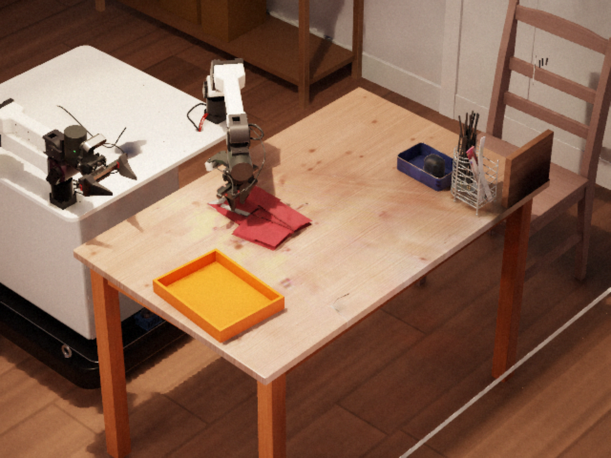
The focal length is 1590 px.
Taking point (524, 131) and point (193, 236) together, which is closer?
point (193, 236)

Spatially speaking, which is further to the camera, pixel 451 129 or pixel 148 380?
pixel 451 129

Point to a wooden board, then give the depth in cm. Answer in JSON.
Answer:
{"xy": [535, 168], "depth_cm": 444.9}

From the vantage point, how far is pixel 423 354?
199.16 inches

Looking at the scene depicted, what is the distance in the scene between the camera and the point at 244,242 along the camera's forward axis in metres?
4.29

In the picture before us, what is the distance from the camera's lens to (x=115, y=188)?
14.644 feet

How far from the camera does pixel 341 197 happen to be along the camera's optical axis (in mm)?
4466

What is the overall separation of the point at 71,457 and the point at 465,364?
49.85 inches

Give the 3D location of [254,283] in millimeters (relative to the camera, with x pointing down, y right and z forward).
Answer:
(142, -132, 4107)

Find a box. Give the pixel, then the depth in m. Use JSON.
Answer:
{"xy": [232, 304], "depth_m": 4.062}

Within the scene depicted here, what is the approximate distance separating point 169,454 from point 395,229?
98.8 cm

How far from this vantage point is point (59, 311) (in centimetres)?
489.4

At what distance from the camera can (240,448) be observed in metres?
4.70

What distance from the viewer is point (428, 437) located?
458.8 cm

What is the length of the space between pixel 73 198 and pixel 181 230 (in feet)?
1.05

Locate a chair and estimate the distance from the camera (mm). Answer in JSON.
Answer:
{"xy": [579, 185], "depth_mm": 5055}

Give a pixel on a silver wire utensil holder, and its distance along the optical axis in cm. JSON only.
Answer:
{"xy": [456, 188], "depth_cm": 442.7}

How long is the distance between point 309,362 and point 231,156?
1.03 m

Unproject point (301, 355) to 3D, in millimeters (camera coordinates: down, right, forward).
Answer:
(312, -11, 3916)

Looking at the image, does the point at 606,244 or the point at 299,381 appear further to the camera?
the point at 606,244

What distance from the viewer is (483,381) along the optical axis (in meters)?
4.96
